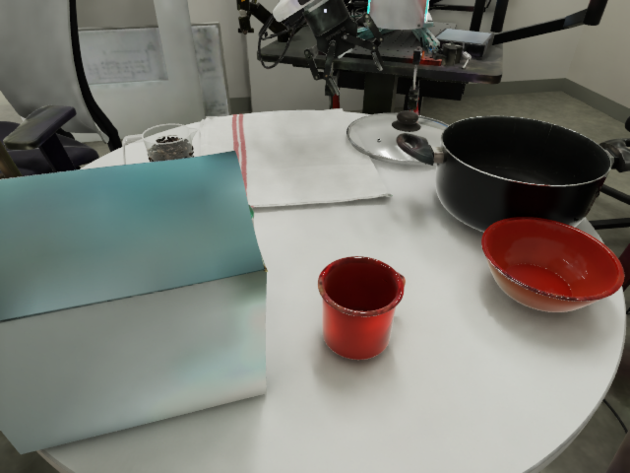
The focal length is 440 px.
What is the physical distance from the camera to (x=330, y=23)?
77.3 cm

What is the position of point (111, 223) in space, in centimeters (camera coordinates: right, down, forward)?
(-17.0, -1.1, 36.5)

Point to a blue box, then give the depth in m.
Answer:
(133,317), 0.341 m

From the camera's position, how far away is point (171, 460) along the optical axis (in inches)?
15.52

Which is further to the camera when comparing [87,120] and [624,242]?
[624,242]

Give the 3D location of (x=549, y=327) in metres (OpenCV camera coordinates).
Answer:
(0.280, 0.109, 0.522)

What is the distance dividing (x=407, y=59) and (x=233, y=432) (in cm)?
92.6

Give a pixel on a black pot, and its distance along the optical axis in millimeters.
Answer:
(527, 174), 796 millimeters

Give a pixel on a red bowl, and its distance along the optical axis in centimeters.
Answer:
[546,247], 60.8 centimeters

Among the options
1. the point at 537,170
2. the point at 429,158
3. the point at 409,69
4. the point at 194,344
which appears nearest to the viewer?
the point at 194,344

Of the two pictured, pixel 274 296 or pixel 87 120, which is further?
pixel 87 120

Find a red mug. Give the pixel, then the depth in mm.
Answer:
(362, 321), 441 mm

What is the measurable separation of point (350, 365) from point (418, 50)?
0.763 meters

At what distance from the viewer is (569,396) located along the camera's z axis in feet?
1.472

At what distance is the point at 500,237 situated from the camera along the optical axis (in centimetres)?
60.3

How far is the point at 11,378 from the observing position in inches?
13.38

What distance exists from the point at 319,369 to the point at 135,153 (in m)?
0.630

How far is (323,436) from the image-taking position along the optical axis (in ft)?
1.357

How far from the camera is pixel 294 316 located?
1.749ft

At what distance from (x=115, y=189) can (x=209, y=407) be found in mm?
228

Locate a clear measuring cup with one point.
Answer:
(175, 130)

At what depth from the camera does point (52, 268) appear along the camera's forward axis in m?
0.333
